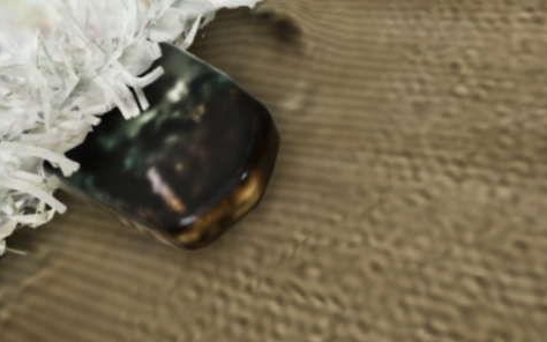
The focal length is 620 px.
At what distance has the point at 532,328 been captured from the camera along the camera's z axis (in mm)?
125

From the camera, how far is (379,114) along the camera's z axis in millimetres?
173

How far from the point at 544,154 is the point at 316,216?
0.056 meters

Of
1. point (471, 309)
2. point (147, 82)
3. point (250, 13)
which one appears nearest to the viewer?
point (471, 309)

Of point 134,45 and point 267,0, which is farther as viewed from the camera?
point 267,0

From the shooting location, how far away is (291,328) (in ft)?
0.466

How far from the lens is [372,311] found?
138 millimetres

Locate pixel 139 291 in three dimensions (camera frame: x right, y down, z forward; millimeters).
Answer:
(-35, 31, 161)

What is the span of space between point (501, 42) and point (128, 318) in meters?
0.125

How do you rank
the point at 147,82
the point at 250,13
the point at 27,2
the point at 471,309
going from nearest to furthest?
the point at 471,309, the point at 27,2, the point at 147,82, the point at 250,13

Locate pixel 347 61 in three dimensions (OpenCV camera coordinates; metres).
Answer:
(0.023, -0.033, 0.190)

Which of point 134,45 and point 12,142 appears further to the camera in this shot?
point 134,45

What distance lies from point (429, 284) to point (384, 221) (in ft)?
0.065

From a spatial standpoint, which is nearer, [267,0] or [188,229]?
[188,229]

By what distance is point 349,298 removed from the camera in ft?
0.465

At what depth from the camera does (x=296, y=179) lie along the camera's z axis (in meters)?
0.168

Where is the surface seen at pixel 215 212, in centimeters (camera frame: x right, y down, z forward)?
(-1.4, 1.0, 15.4)

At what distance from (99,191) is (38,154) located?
20 millimetres

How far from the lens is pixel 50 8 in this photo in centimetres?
15.7

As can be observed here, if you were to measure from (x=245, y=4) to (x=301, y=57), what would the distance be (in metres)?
0.025

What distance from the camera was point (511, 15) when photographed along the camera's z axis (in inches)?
6.95

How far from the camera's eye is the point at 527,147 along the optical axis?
5.87 inches
